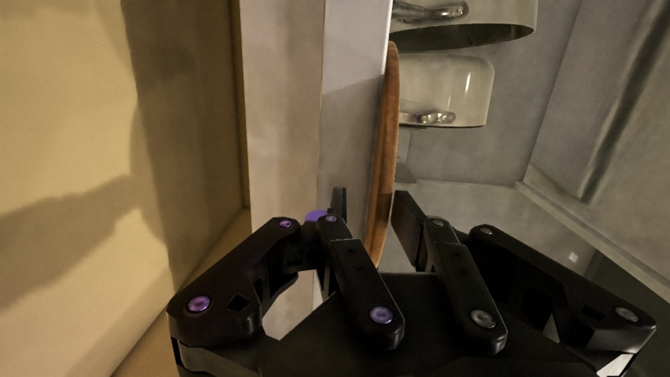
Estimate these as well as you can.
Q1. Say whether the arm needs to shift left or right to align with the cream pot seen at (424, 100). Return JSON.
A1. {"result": "right"}

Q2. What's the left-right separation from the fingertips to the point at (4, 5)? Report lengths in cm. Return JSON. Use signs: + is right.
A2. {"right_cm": -17.4}

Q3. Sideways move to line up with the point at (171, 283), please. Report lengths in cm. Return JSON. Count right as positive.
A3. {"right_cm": -18.0}

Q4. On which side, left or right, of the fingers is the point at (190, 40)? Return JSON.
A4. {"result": "left"}

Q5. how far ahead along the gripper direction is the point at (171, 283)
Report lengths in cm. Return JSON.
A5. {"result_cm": 8.5}

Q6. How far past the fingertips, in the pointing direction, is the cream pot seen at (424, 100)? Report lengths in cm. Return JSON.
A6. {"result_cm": 37.5}

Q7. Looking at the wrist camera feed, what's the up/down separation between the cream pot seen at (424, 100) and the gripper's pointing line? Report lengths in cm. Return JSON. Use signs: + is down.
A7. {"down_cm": -1.4}

